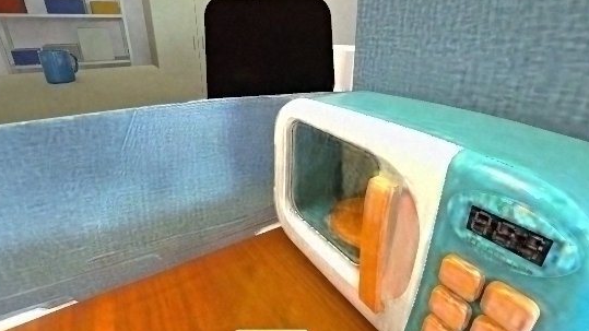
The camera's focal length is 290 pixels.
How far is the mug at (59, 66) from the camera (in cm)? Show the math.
Real size ≈ 11.0 cm
Edge pixels: (42, 67), (78, 65)
Apparent size = √((78 − 42)² + (67 − 65)²) = 36 px
Distance = focal length × real size / apparent size = 290 × 11.0 / 36 = 88.6 cm
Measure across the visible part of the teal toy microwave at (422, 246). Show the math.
Real size ≈ 16.3 cm
Edge pixels: (377, 329), (494, 116)
Apparent size = √((494 − 377)² + (329 − 116)²) = 243 px
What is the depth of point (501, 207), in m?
0.12
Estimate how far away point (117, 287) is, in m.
0.26
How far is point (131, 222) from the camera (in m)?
0.40
